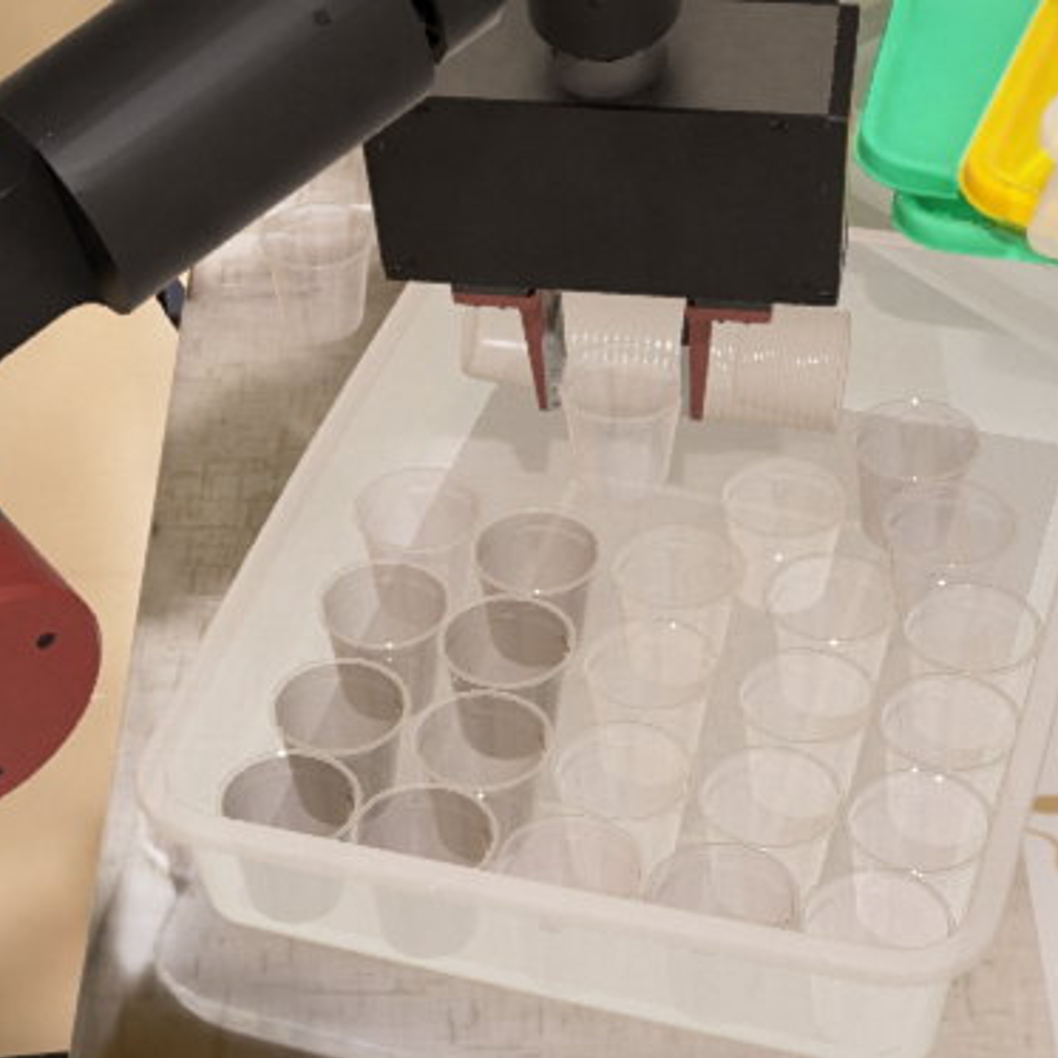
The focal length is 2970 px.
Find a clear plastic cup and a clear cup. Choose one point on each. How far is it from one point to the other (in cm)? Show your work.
Clear plastic cup: pixel (628, 424), depth ≈ 96.8 cm
Clear cup: pixel (804, 713), depth ≈ 95.0 cm
Gap in the image plane ≈ 10.9 cm
Depth gap = 96.8 − 95.0 = 1.8 cm
Total distance = √(gap in the image plane² + depth gap²) = √(10.9² + 1.8²) = 11.0 cm
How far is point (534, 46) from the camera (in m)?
0.847
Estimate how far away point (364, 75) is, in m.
0.671
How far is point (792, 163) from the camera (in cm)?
83.9
